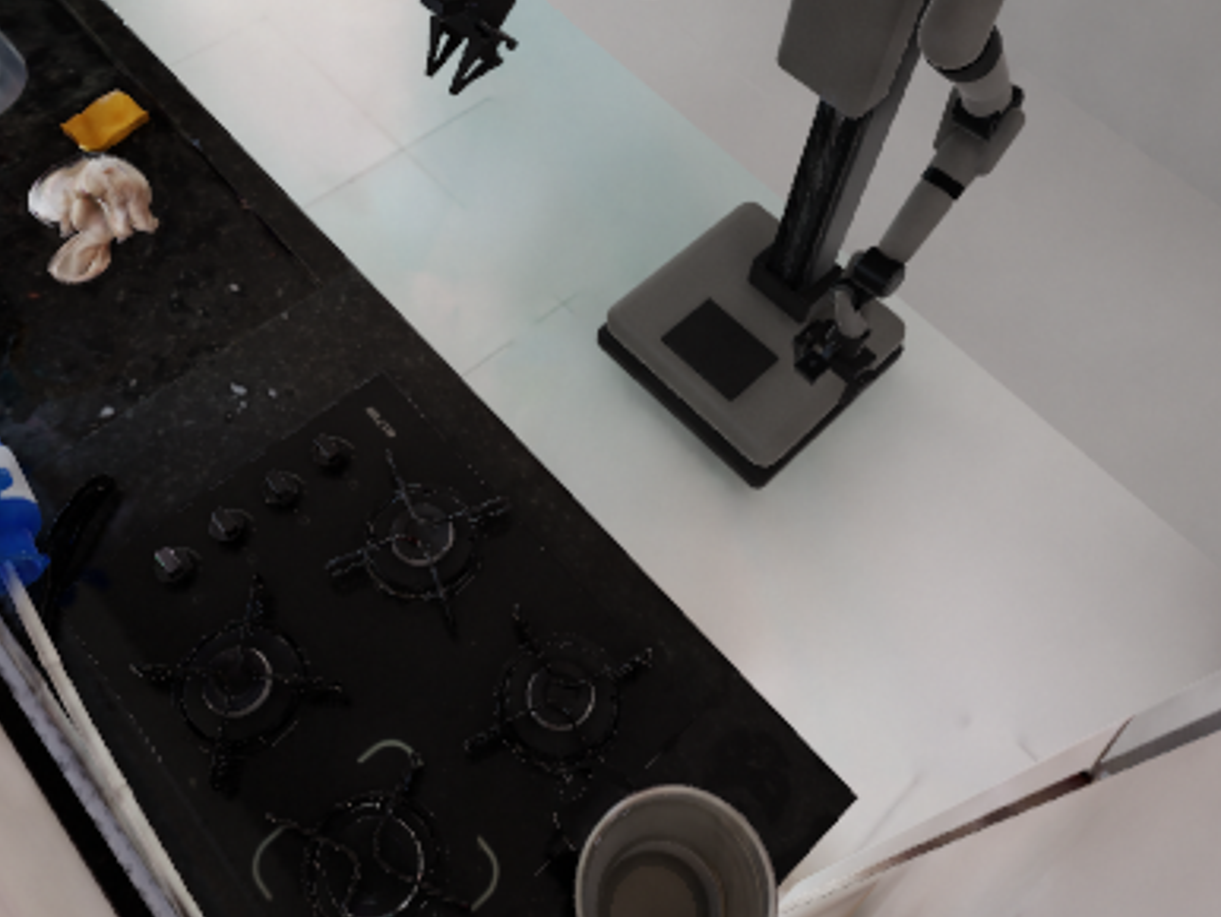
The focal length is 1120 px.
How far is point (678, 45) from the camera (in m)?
3.03
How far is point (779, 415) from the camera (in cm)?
222.3
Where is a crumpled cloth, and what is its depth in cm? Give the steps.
Pixel: (80, 191)
Opposite edges: (76, 155), (109, 262)
Apparent span = √((109 − 76)² + (262 − 155)²) = 112 px
True span ≈ 15.3 cm
Depth = focal length × true span ÷ apparent span = 1120 × 15.3 ÷ 112 = 153.0 cm
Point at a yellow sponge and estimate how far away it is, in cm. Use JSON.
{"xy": [121, 109], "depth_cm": 163.5}
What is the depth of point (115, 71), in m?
1.69
